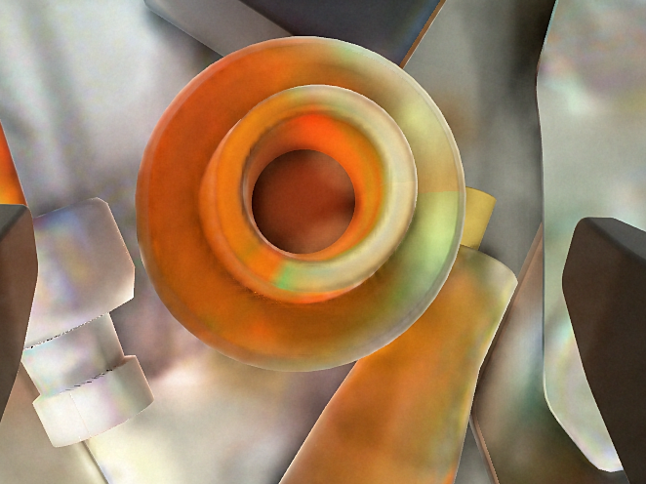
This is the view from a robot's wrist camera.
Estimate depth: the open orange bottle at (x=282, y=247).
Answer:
It's 99 mm away.
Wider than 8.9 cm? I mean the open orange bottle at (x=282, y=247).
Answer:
no
